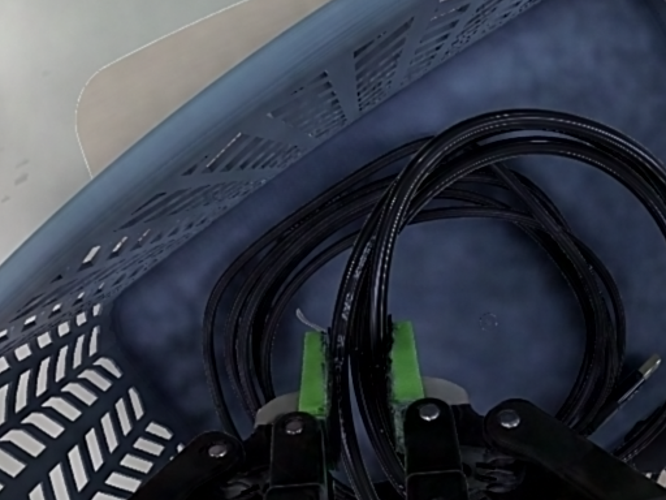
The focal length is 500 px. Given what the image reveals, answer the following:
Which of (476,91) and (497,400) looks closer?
(476,91)

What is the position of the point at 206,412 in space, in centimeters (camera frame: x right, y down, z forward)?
(-5.8, 7.5, 22.0)

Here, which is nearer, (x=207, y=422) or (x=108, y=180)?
(x=108, y=180)

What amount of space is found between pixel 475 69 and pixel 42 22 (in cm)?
127.5

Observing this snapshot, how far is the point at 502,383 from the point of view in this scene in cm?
21.1

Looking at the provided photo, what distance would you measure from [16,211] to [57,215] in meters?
1.34

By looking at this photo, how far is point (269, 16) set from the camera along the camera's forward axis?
0.610 ft

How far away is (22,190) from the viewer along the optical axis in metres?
1.13

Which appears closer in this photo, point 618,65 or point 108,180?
point 108,180

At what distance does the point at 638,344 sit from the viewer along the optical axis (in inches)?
8.09

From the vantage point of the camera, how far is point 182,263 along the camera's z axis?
0.20 metres

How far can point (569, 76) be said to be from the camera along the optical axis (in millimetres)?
183

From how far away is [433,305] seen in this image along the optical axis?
8.06 inches

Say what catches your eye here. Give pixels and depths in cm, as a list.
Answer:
- blue-grey plastic basket [422,80]: 18.6 cm

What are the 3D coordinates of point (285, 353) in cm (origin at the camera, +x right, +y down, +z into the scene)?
(-2.0, 4.4, 21.2)

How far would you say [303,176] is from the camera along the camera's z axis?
0.643ft

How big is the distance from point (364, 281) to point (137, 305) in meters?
0.12

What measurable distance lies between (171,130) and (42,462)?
133 mm
